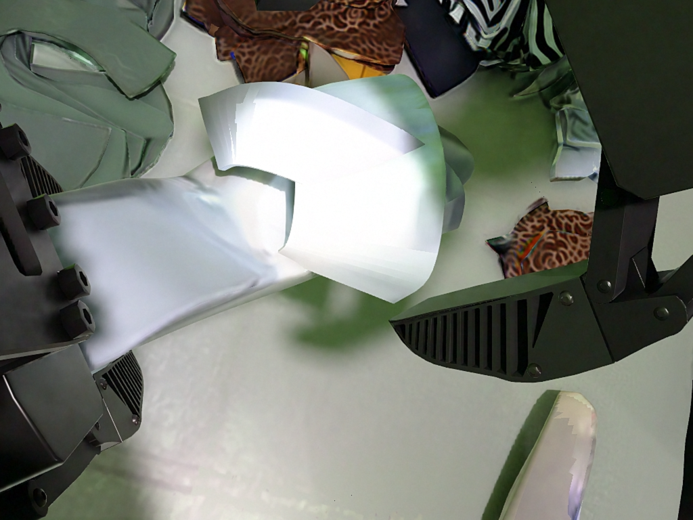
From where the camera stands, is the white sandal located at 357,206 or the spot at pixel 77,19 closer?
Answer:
the white sandal located at 357,206
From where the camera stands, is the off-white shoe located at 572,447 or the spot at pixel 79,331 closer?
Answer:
the spot at pixel 79,331
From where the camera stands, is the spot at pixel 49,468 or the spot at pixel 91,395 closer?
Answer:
the spot at pixel 49,468
